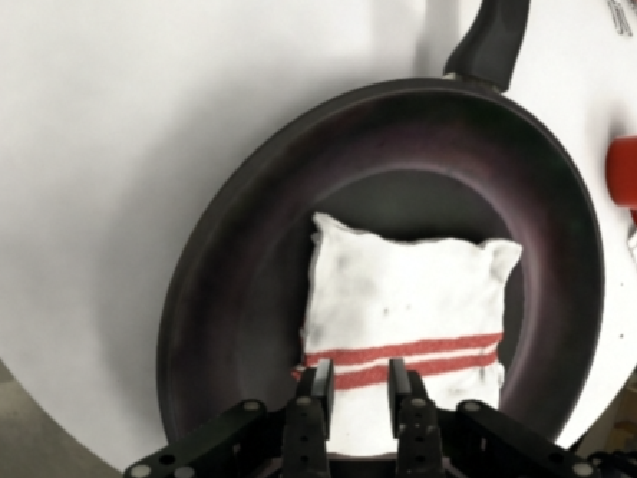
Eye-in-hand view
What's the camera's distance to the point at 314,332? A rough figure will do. 21 cm.
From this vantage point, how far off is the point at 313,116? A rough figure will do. 16 cm.
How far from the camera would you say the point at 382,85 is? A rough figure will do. 17 cm.
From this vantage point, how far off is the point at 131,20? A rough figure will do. 18 cm.
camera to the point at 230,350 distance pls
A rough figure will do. 21 cm.
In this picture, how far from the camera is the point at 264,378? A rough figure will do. 22 cm.
